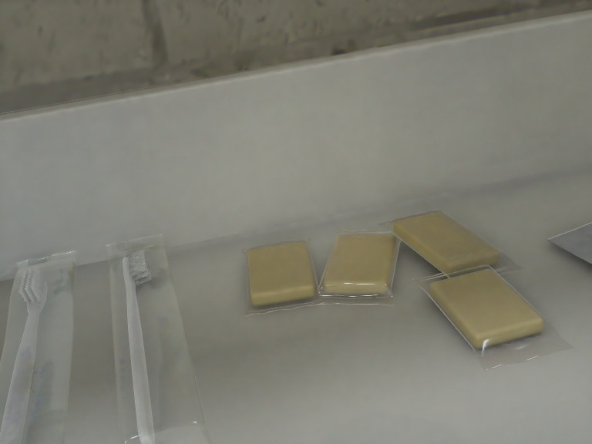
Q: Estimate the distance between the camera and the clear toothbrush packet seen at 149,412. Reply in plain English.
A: The clear toothbrush packet seen at 149,412 sits about 321 mm away.
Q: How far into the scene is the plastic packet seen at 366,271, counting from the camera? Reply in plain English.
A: I'd estimate 407 mm.
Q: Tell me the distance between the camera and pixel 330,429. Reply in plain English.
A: Approximately 315 mm.
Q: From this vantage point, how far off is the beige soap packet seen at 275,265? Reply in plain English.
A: About 426 mm.
